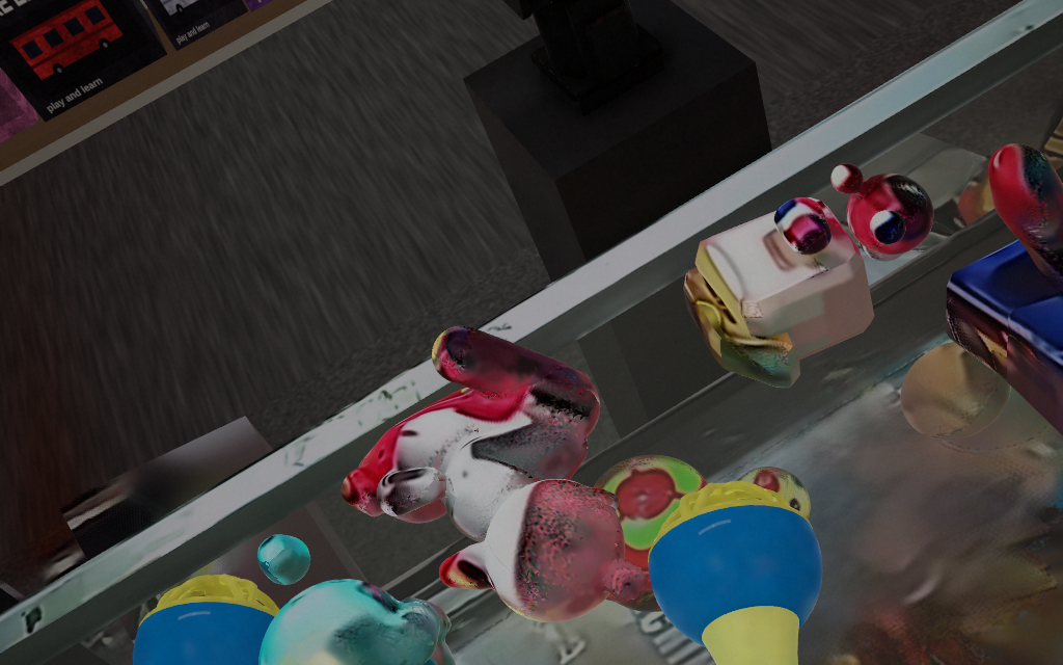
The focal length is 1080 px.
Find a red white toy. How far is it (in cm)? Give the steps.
Location: (461, 455)
Edge pixels: (458, 588), (592, 383)
Size in the image = √((592 - 458)² + (588 - 383)²) = 245 px
True size ≈ 10.6 cm
Depth = focal length · true size / size in the image = 1080 · 10.6 / 245 = 46.7 cm
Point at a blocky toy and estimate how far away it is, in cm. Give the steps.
Location: (752, 319)
Edge pixels: (702, 337), (860, 252)
Size in the image = √((860 - 702)² + (337 - 252)²) = 179 px
True size ≈ 7.8 cm
Depth = focal length · true size / size in the image = 1080 · 7.8 / 179 = 47.1 cm
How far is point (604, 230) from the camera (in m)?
0.67
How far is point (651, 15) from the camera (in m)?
0.70
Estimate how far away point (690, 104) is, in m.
0.64
